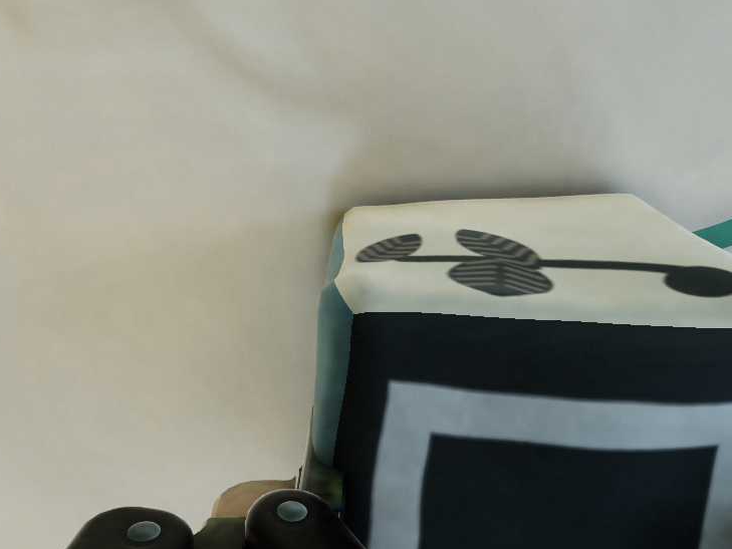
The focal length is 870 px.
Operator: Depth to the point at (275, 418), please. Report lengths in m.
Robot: around 0.217 m
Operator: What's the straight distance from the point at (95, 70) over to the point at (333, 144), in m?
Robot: around 0.056 m
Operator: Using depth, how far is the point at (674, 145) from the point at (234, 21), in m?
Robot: around 0.104 m
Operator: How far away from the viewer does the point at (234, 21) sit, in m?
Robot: around 0.191 m
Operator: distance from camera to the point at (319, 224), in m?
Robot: around 0.204 m
